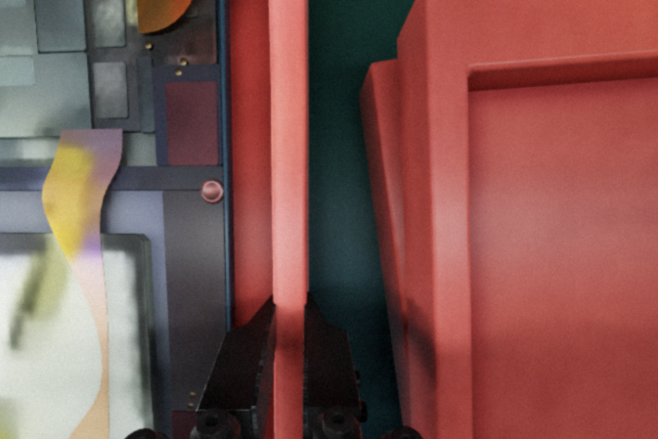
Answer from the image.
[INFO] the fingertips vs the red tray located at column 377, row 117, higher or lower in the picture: lower
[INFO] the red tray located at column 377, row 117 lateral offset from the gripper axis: right by 3.5 cm
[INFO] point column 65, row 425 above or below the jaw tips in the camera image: below
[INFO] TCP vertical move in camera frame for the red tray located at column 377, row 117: up
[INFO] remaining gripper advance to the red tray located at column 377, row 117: 2.6 cm
